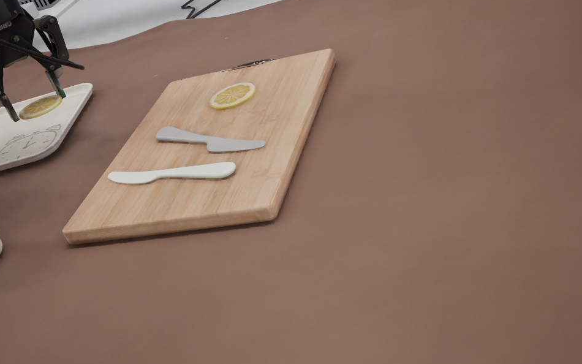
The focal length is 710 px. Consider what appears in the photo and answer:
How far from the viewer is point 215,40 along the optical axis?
1146 mm

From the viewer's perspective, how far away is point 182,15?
4.479 feet

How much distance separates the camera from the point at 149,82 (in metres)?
1.08

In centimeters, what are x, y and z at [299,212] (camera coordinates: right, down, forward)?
(0.8, 2.8, 66.6)

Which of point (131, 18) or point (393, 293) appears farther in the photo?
point (131, 18)

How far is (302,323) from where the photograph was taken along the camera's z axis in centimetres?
54.1

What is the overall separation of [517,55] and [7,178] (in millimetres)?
665

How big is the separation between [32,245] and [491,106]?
0.51 m

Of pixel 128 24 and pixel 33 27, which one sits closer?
pixel 33 27

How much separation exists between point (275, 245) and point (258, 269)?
0.03 meters

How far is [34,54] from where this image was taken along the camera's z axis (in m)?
0.80

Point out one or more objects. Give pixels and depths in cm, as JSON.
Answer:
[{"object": "grey knife", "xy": [177, 133], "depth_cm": 83.0}, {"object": "white knife", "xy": [216, 168], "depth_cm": 72.9}]

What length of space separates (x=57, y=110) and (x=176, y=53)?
20.9 cm

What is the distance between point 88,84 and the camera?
1.12m

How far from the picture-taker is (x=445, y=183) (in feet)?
2.07

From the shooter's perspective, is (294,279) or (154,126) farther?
(154,126)

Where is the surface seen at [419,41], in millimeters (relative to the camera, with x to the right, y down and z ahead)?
(161, -175, 891)

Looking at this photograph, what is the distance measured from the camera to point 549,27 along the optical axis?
0.81 meters
